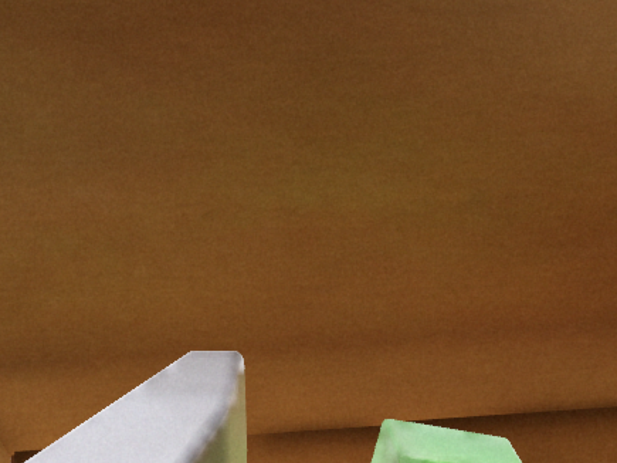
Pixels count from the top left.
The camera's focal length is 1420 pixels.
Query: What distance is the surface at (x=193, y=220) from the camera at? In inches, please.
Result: 7.7 inches
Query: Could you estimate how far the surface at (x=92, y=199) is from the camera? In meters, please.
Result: 0.190 meters
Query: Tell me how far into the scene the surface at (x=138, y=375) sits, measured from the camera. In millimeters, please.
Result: 242 millimeters
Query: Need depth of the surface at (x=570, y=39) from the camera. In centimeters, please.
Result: 16.3 centimeters
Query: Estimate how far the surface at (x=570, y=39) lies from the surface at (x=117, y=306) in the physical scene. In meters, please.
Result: 0.088 meters
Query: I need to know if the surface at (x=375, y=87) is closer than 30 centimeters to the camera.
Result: Yes
